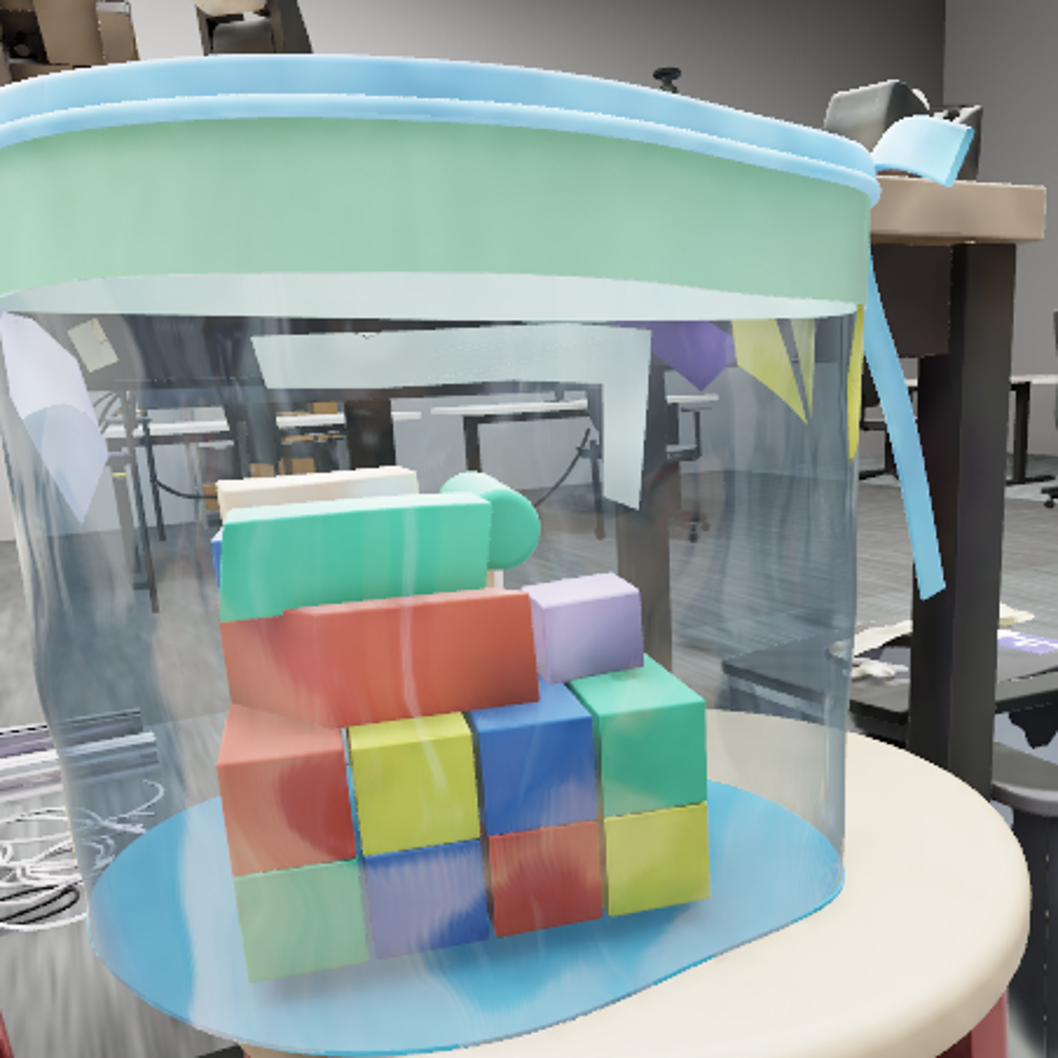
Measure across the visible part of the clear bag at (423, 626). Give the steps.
True size ≈ 26.2 cm
Edge pixels: (397, 1055), (459, 61)
Apparent size = √((459 − 397)² + (1055 − 61)²) = 996 px
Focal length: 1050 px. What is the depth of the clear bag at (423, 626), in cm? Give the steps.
Distance = focal length × true size / apparent size = 1050 × 26.2 / 996 = 27.6 cm
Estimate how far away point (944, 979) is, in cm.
33.1
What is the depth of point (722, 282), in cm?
29.0
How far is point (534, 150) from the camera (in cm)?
25.2
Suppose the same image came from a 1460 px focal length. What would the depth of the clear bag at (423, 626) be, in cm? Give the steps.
Distance = focal length × true size / apparent size = 1460 × 26.2 / 996 = 38.4 cm
